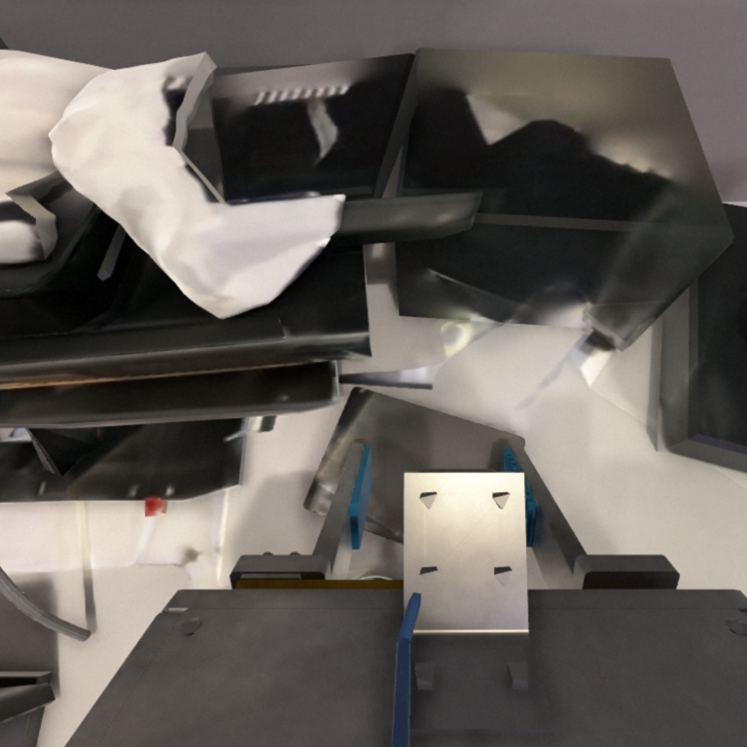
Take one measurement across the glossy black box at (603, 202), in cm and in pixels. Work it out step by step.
True size: about 15.0 cm
Edges: (396, 194), (724, 208)
Apparent size = sqrt((724 - 396)^2 + (208 - 194)^2) = 328 px
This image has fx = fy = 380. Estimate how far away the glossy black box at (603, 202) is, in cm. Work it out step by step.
Depth = focal length * true size / apparent size = 380 * 15.0 / 328 = 17.4 cm
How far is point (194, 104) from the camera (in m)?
0.152
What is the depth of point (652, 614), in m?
0.089
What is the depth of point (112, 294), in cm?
14.8
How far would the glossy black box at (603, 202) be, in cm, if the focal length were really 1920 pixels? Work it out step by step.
Depth = focal length * true size / apparent size = 1920 * 15.0 / 328 = 87.8 cm
